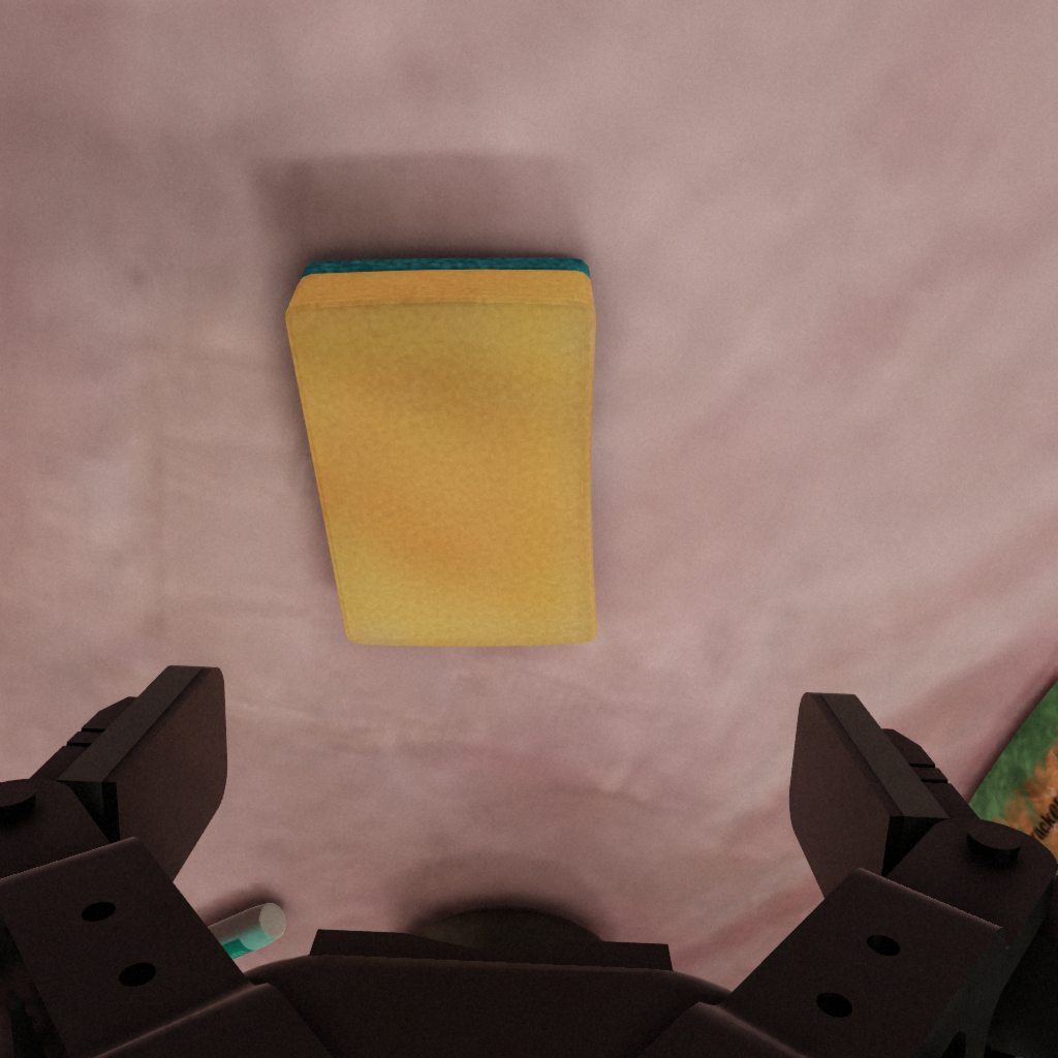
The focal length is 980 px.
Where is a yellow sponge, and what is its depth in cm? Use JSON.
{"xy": [480, 532], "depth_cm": 25.0}
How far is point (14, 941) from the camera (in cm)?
7.3
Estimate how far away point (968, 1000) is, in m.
0.076
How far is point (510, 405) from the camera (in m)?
0.226
